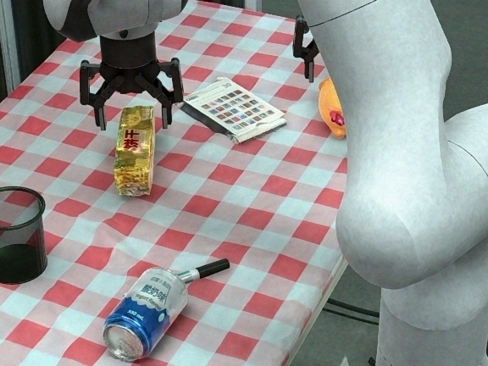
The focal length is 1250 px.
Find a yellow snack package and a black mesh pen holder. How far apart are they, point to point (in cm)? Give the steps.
Yellow snack package: pixel (141, 120), depth ≈ 182.0 cm
Black mesh pen holder: pixel (18, 222), depth ≈ 163.8 cm
Offset in the image plane ≈ 20.5 cm
Depth offset = 182.0 − 163.8 = 18.2 cm
Straight-line distance = √(offset in the image plane² + depth offset²) = √(20.5² + 18.2²) = 27.4 cm
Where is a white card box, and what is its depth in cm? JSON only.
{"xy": [228, 102], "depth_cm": 192.7}
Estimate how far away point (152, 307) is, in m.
1.467
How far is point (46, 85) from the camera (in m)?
1.994
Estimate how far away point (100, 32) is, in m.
1.525
